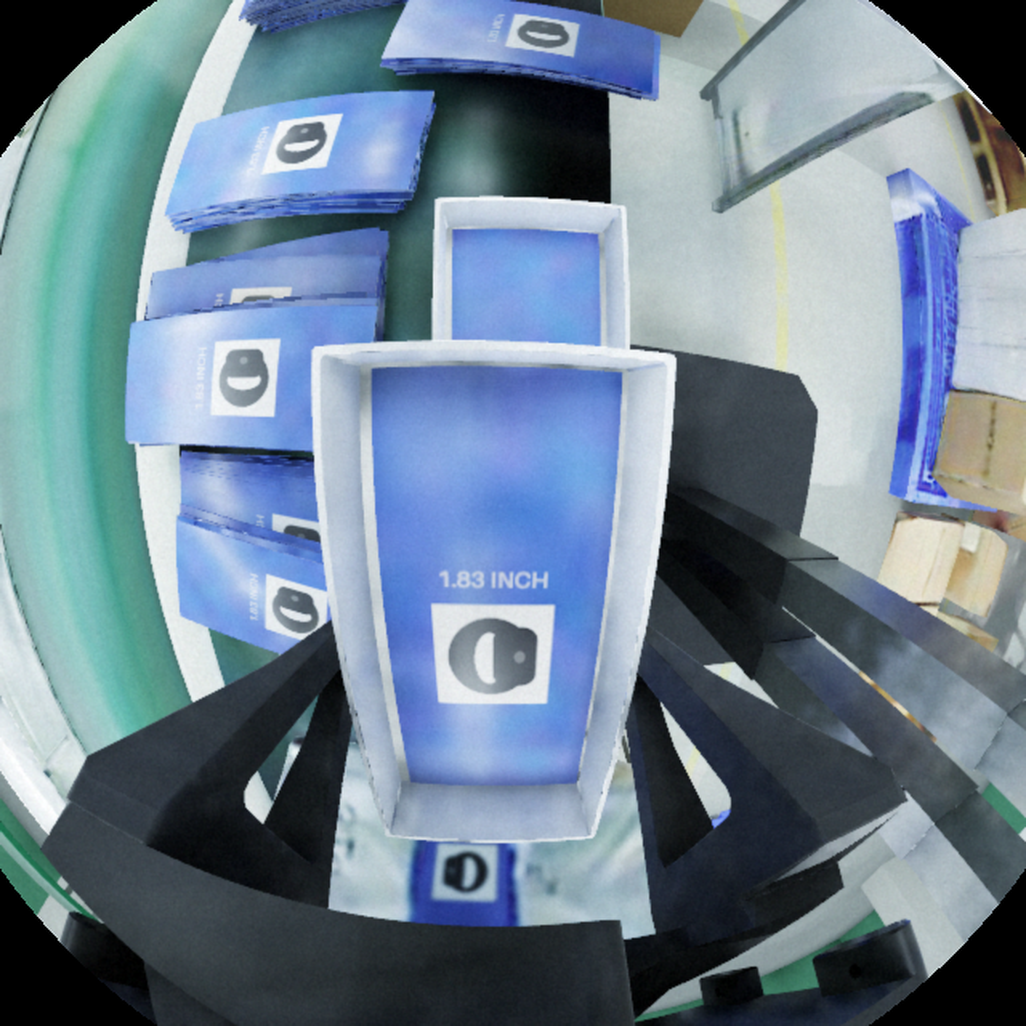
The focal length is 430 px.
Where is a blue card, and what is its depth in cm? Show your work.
Pixel: (541, 512)
Edge pixels: (380, 575), (607, 575)
Apparent size = 607 - 380 = 227 px
Real size ≈ 6.0 cm
Distance from the camera = focal length * real size / apparent size = 430 * 6.0 / 227 = 11.4 cm
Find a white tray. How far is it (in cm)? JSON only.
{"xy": [342, 478], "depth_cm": 8.9}
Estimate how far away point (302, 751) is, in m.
0.080
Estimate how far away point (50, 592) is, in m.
0.208
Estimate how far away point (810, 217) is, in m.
0.787
